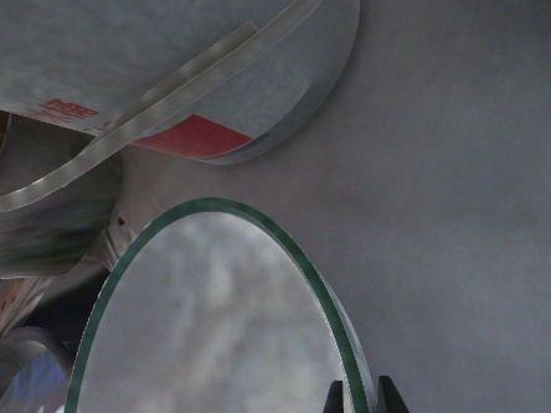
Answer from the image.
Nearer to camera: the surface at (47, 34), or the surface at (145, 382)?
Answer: surface at (47, 34)
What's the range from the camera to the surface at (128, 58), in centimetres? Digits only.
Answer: 14.3
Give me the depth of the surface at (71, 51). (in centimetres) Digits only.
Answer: 13.6
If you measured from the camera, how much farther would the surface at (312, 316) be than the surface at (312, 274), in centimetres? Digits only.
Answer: 6.5
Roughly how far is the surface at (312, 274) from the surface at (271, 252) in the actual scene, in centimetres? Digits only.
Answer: 6.1
